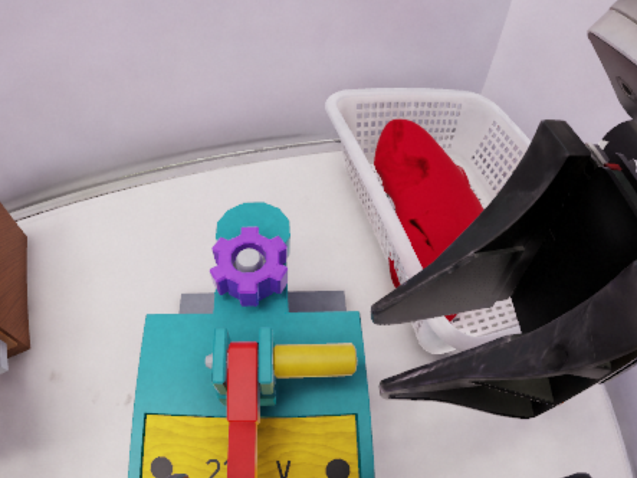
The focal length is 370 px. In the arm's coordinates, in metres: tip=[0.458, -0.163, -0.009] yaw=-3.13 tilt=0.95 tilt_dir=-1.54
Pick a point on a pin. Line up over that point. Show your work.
Pin: pixel (302, 357)
Going straight down, the gripper lands at: (240, 475)
Gap right in the image ≈ 0.027 m
Gap up in the image ≈ 0.054 m
Image right, in the arm's axes = (cos(yaw), sin(yaw)) = (cos(-3.13), sin(-3.13)) = (-1.000, -0.012)
Image up, in the arm's axes = (-sin(yaw), cos(yaw)) = (0.012, -1.000)
Move = gap right · image right + gap up · image up = 0.027 · (-1.000, -0.012) + 0.054 · (0.012, -1.000) = (-0.026, -0.054) m
New position = tip + move = (0.458, -0.163) + (-0.026, -0.054) = (0.432, -0.217) m
Distance to move = √((-0.026)² + (-0.054)²) = 0.060 m
Lined up before the move (within 0.02 m)? 0.060 ≥ 0.02, so no
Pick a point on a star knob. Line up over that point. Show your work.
Star knob: pixel (271, 282)
Going straight down, the gripper lands at: (240, 475)
Gap right in the image ≈ 0.011 m
Gap up in the image ≈ 0.107 m
Image right, in the arm's axes = (cos(yaw), sin(yaw)) = (cos(-3.13), sin(-3.13)) = (-1.000, -0.012)
Image up, in the arm's axes = (-sin(yaw), cos(yaw)) = (0.012, -1.000)
Move = gap right · image right + gap up · image up = 0.011 · (-1.000, -0.012) + 0.107 · (0.012, -1.000) = (-0.010, -0.107) m
New position = tip + move = (0.458, -0.163) + (-0.010, -0.107) = (0.448, -0.270) m
Distance to move = √((-0.010)² + (-0.107)²) = 0.107 m
Lined up before the move (within 0.02 m)? 0.107 ≥ 0.02, so no
